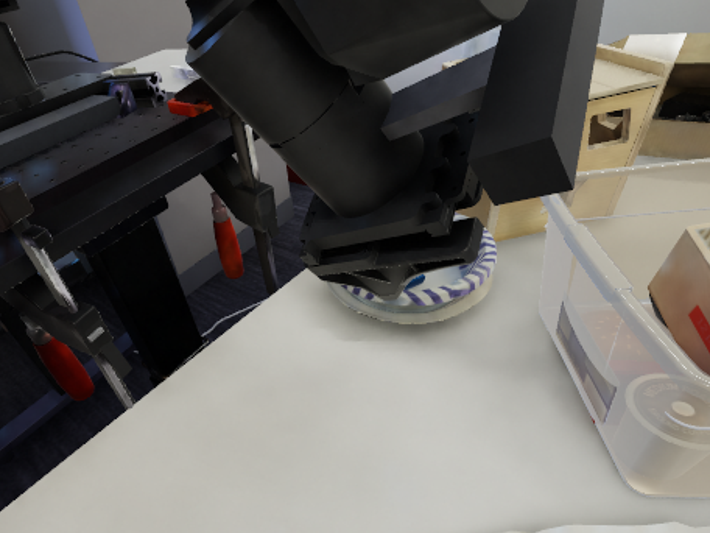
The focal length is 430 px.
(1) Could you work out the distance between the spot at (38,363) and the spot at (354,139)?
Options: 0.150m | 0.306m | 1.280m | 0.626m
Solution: 1.280m
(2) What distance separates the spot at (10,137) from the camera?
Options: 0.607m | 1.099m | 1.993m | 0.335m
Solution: 0.335m
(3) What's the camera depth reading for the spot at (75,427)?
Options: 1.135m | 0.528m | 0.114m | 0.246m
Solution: 1.135m
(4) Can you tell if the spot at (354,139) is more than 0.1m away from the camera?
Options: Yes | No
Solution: Yes
